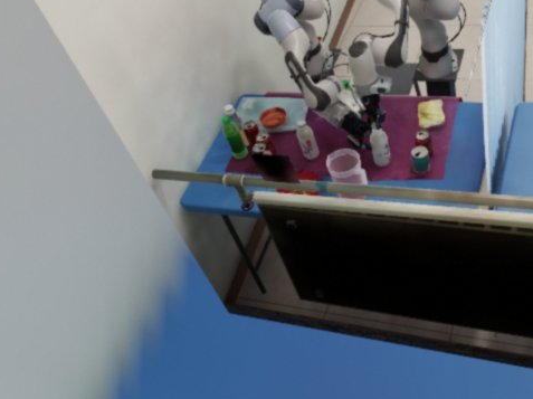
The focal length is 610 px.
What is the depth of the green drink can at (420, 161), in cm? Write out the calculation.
Actual span ~ 10.3 cm
Edge pixels: (419, 146), (422, 173)
Apparent span = sqrt((422 - 419)**2 + (173 - 146)**2) = 27 px
Distance from the camera = focal length * actual span / apparent span = 610 * 10.3 / 27 = 232.7 cm
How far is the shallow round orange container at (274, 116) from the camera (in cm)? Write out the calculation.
Actual span ~ 12.4 cm
Edge pixels: (261, 124), (285, 111)
Apparent span = sqrt((285 - 261)**2 + (124 - 111)**2) = 27 px
Distance from the camera = focal length * actual span / apparent span = 610 * 12.4 / 27 = 280.1 cm
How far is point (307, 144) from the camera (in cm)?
247.7
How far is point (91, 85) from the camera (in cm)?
202.3
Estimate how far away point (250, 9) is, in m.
3.112
